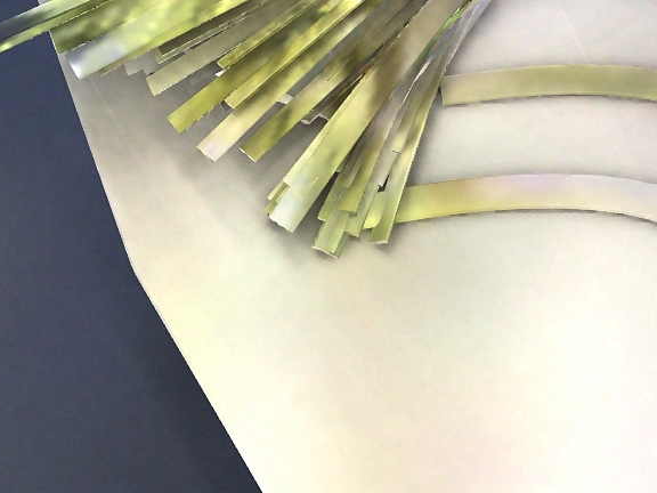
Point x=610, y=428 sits 0.23 meters from the camera.
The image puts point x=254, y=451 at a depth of 0.26 meters.
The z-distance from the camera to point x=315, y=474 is 0.25 meters.
